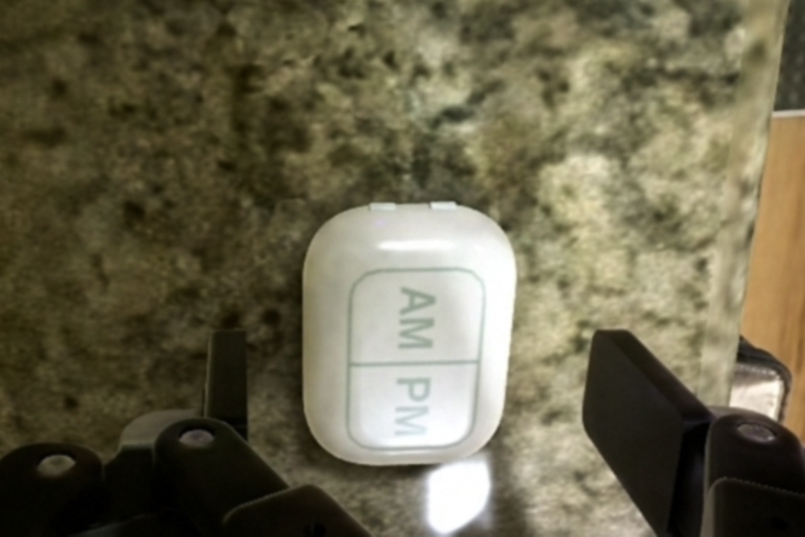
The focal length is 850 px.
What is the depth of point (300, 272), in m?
0.191
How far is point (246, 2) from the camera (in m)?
0.169
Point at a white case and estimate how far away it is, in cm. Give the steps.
Pixel: (388, 373)
Opposite edges: (409, 204), (409, 464)
Span in pixels = 464 − 204 = 260 px
Actual span ≈ 5.7 cm
Distance from the camera = focal length × actual span / span in pixels = 850 × 5.7 / 260 = 18.6 cm
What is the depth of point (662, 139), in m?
0.184
